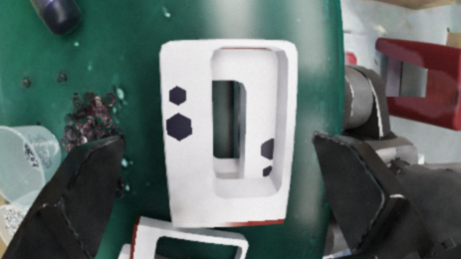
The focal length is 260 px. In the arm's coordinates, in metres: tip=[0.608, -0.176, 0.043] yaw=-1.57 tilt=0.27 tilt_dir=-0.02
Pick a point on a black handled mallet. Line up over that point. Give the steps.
Black handled mallet: at (62, 10)
Going straight down, the gripper lands at: (214, 102)
Gap right in the picture ≈ -0.107 m
Gap up in the picture ≈ 0.075 m
Picture right, in the arm's axes = (cos(yaw), sin(yaw)) = (cos(-1.57), sin(-1.57)) = (0.001, -1.000)
Picture up, in the arm's axes = (-sin(yaw), cos(yaw)) = (1.000, 0.001)
Move = gap right · picture right + gap up · picture up = -0.107 · (0.001, -1.000) + 0.075 · (1.000, 0.001) = (0.075, 0.107) m
Target = tip + move = (0.608, -0.176) + (0.075, 0.107) = (0.683, -0.069) m
Length of the move = √(0.075² + 0.107²) = 0.131 m
Lined up before moving (within 0.02 m)? 0.131 ≥ 0.02, so no
